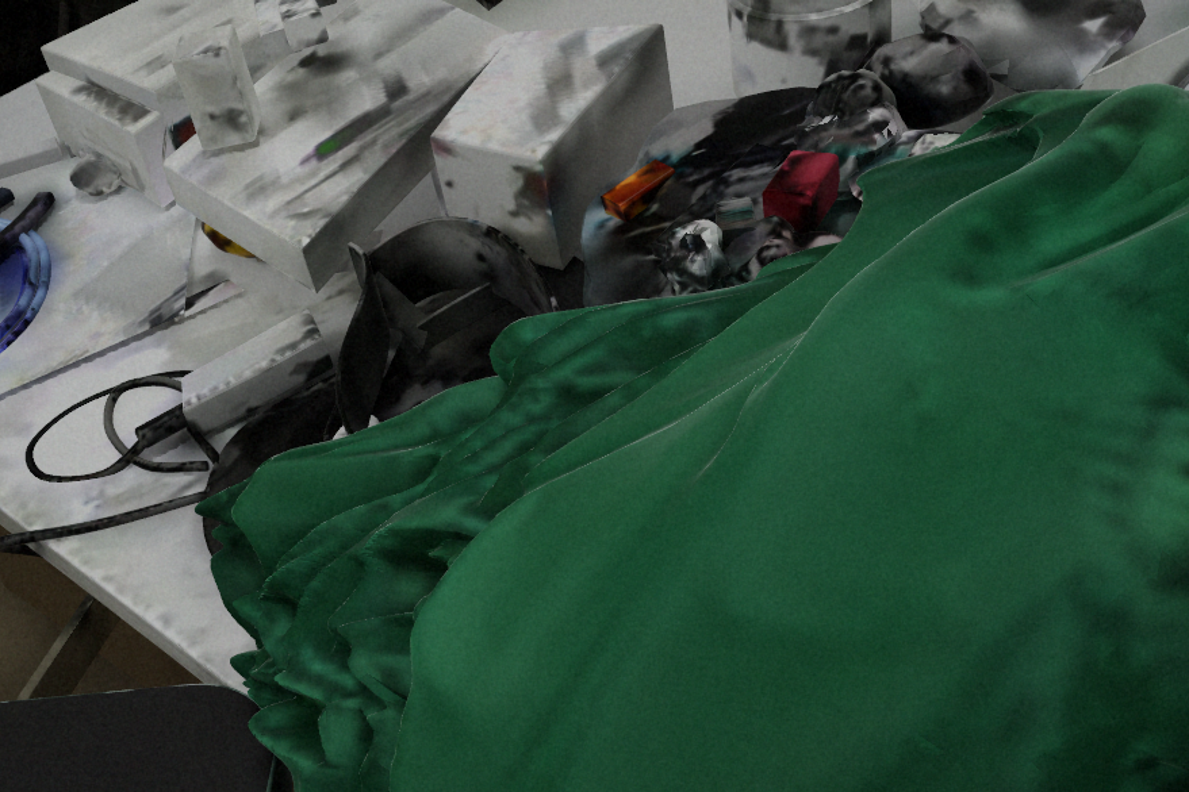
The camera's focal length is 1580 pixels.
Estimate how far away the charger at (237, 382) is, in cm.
89.9
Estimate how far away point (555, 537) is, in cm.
57.3
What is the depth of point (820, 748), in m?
0.488
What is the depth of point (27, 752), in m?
0.710
